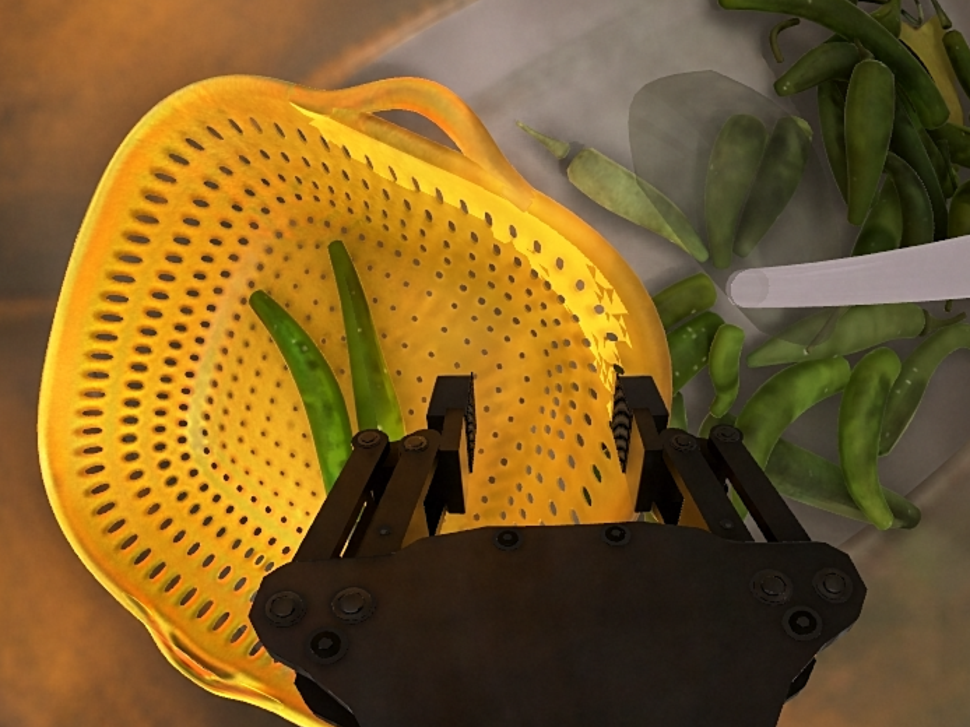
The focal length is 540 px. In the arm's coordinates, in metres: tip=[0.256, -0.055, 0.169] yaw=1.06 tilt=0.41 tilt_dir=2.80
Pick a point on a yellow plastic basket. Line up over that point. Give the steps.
Yellow plastic basket: at (611, 501)
Going straight down, the gripper lands at: (548, 352)
Gap right in the image ≈ 0.020 m
Gap up in the image ≈ -0.038 m
Image right, in the arm's axes = (cos(yaw), sin(yaw)) = (cos(1.06), sin(1.06)) = (0.489, 0.872)
Image up, in the arm's axes = (-sin(yaw), cos(yaw)) = (-0.872, 0.489)
Move = gap right × image right + gap up × image up = 0.020 × (0.489, 0.872) + (-0.038) × (-0.872, 0.489) = (0.043, -0.001) m
Goal = tip + move = (0.256, -0.055) + (0.043, -0.001) = (0.299, -0.056) m
Distance to move = √(0.043² + (-0.001)²) = 0.043 m
Lined up before moving (within 0.02 m)? 0.043 ≥ 0.02, so no
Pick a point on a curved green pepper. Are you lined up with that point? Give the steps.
Curved green pepper: at (909, 399)
Going straight down, the gripper lands at: (548, 352)
Gap right in the image ≈ 0.170 m
Gap up in the image ≈ -0.023 m
Image right, in the arm's axes = (cos(yaw), sin(yaw)) = (cos(1.06), sin(1.06)) = (0.489, 0.872)
Image up, in the arm's axes = (-sin(yaw), cos(yaw)) = (-0.872, 0.489)
Move = gap right × image right + gap up × image up = 0.170 × (0.489, 0.872) + (-0.023) × (-0.872, 0.489) = (0.103, 0.137) m
Goal = tip + move = (0.256, -0.055) + (0.103, 0.137) = (0.359, 0.082) m
Distance to move = √(0.103² + 0.137²) = 0.171 m
Lined up (within 0.02 m)? 0.171 ≥ 0.02, so no
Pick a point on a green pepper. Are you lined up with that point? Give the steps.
Green pepper: at (872, 125)
Going straight down, the gripper lands at: (548, 352)
Gap right in the image ≈ 0.139 m
Gap up in the image ≈ 0.096 m
Image right, in the arm's axes = (cos(yaw), sin(yaw)) = (cos(1.06), sin(1.06)) = (0.489, 0.872)
Image up, in the arm's axes = (-sin(yaw), cos(yaw)) = (-0.872, 0.489)
Move = gap right × image right + gap up × image up = 0.139 × (0.489, 0.872) + 0.096 × (-0.872, 0.489) = (-0.016, 0.168) m
Goal = tip + move = (0.256, -0.055) + (-0.016, 0.168) = (0.240, 0.113) m
Distance to move = √((-0.016)² + 0.168²) = 0.169 m
Lined up (within 0.02 m)? 0.169 ≥ 0.02, so no
